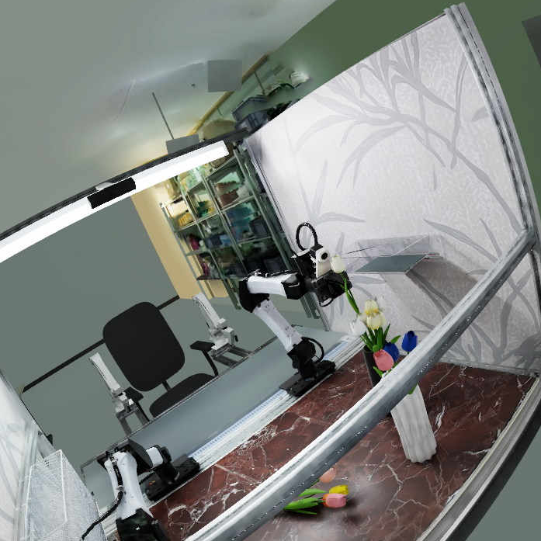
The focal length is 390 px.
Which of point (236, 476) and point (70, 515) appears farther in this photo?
point (236, 476)

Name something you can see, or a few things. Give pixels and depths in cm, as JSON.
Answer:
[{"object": "white ribbed vase", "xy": [415, 429], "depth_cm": 76.7}, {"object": "white wire mesh basket", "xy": [81, 493], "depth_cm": 73.4}, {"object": "flowers", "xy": [335, 501], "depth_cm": 73.4}, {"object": "clear container", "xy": [405, 251], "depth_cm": 103.1}]

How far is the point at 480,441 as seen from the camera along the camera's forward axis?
759 millimetres

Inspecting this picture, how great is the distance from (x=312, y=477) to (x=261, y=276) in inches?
35.53

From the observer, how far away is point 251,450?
3.703ft

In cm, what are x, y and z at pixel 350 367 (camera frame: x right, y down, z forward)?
(28.8, 34.8, 136.2)

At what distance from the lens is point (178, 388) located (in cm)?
258.7

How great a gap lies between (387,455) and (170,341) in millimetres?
2063

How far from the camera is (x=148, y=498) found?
3.379 feet

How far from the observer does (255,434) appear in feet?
3.956

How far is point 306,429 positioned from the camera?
1121 millimetres

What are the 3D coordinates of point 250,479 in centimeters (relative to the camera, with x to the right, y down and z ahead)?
(-6.0, 58.6, 99.6)

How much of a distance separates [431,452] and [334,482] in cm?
24.9

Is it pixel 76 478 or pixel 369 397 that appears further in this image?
pixel 76 478

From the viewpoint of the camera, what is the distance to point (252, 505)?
0.390 meters

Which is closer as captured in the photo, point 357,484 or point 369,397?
point 369,397

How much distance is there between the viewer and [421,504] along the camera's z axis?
2.223 feet

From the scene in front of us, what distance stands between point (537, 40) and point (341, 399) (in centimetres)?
184.7
